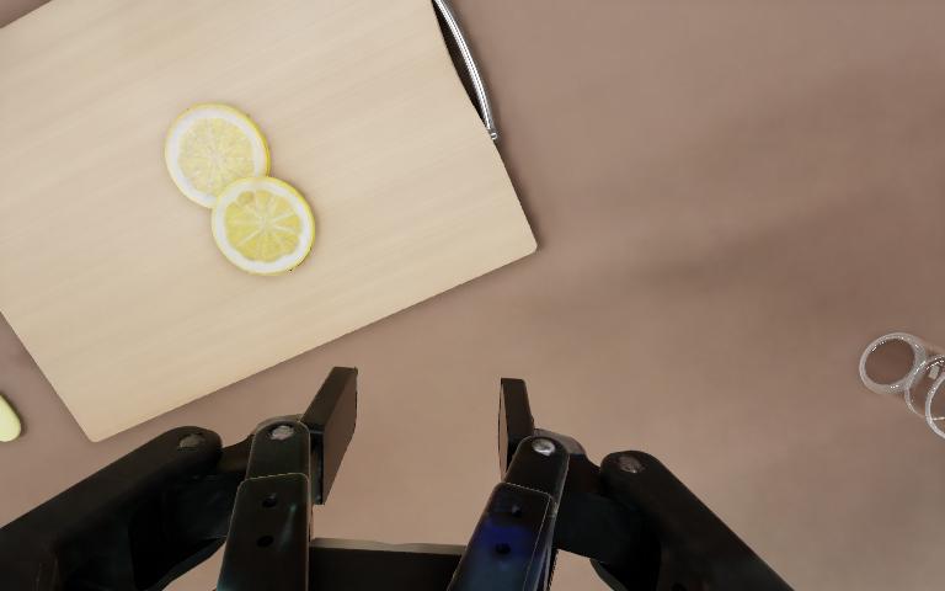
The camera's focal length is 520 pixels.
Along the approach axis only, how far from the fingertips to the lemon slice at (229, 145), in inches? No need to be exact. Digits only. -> 6
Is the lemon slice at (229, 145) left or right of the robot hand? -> left
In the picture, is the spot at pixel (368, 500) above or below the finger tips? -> below
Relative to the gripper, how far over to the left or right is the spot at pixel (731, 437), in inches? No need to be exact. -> 8 right
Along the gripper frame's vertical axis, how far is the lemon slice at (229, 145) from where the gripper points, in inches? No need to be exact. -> 3 up
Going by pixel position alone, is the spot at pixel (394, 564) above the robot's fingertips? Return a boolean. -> false
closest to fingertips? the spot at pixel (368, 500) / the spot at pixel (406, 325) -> spot at pixel (406, 325)
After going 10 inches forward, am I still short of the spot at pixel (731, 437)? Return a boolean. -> false
